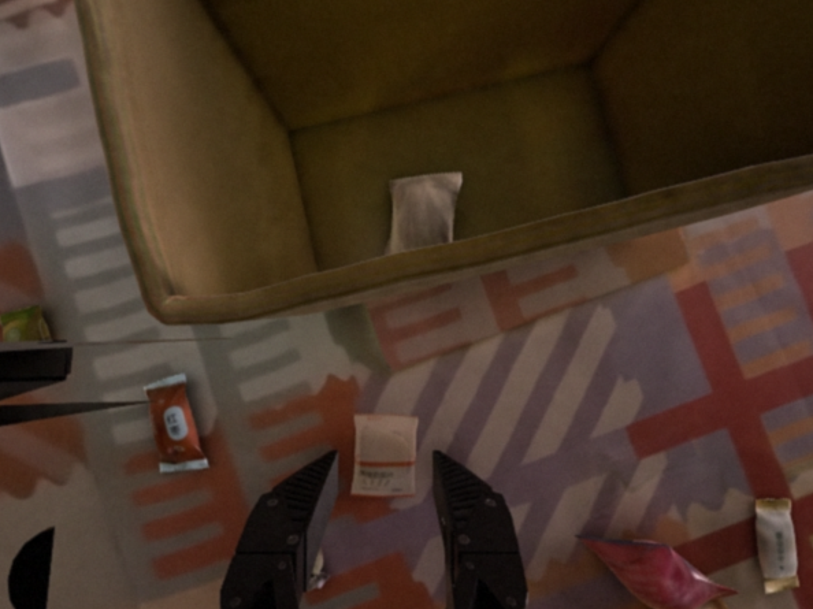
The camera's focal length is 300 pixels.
Does reaching the surface at (x=754, y=534) mean moving the hand left or right?
[a] right
[b] left
Answer:
[a]
to reach the surface at (x=711, y=537) do the jaws go right?
[a] Yes
[b] No
Answer:
[a]
What lateral offset separates the surface at (x=743, y=409) from the gripper's fingertips?
[a] left: 253 millimeters
[b] right: 253 millimeters
Answer:
[b]
In the gripper's frame of reference, is the surface at (x=743, y=409) up or down from the jaws' axis, and how much?
[a] down: 31 millimeters
[b] up: 31 millimeters
Answer:
[b]
